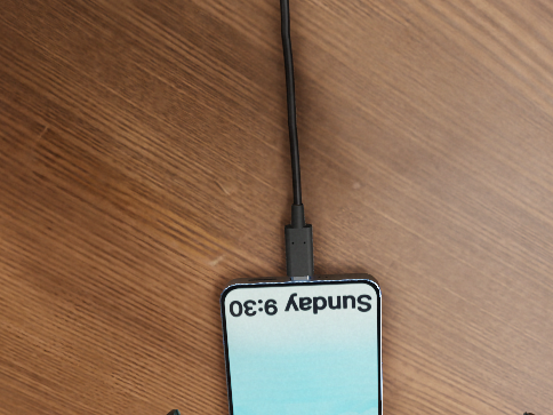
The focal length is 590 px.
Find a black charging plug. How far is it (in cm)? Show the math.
Location: (294, 253)
Endpoints: (284, 242), (313, 241)
Size in the image = sqrt((313 - 284)^2 + (242 - 241)^2) = 29 px
True size: about 1.2 cm
Distance = focal length * true size / size in the image = 590 * 1.2 / 29 = 24.4 cm
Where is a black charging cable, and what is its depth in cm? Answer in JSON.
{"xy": [287, 53], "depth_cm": 23.6}
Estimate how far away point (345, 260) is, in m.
0.26
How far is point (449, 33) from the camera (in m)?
0.24
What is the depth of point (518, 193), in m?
0.26
